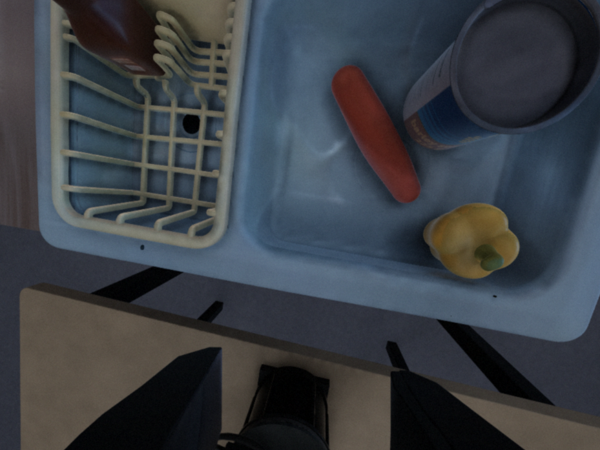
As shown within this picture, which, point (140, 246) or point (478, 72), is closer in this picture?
point (478, 72)

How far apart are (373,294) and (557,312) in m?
0.113

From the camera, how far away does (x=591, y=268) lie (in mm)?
155

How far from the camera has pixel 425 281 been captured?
0.167 meters

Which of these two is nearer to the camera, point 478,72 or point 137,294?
point 478,72

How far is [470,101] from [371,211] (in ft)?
0.338

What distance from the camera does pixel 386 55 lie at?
7.73 inches

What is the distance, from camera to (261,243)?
17.8 centimetres

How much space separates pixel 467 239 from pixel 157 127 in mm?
265

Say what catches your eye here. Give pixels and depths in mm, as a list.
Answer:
- orange-red carrot (357, 90): 179 mm
- yellow dish rack (166, 2): 165 mm
- yellow bell pepper (466, 234): 162 mm

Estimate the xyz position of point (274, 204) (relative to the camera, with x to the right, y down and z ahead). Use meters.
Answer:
(-0.023, -0.018, 0.223)

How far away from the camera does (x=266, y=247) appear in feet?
0.581

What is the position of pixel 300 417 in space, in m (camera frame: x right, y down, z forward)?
(0.000, 0.188, 0.239)

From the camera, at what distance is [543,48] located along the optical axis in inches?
4.97

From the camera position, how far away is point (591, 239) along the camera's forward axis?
153 millimetres

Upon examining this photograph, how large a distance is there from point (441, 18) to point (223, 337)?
366 millimetres

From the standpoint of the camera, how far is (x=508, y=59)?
0.421 feet
